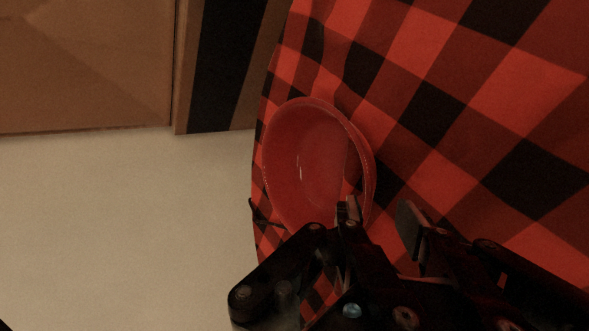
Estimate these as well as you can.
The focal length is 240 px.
The separation between the fingertips and point (258,208) measures three hundred seventeen millimetres.
In its own frame, the gripper should go toward point (406,15) by twenty-six millimetres to the right and one hundred thirty-seven millimetres up.
The forward offset of point (406,15) from the gripper's fingertips along the tool axis is eighty-three millimetres.
Depth aside, aligning with point (530,69) needs a move of ninety millimetres to the right and ninety-one millimetres up.
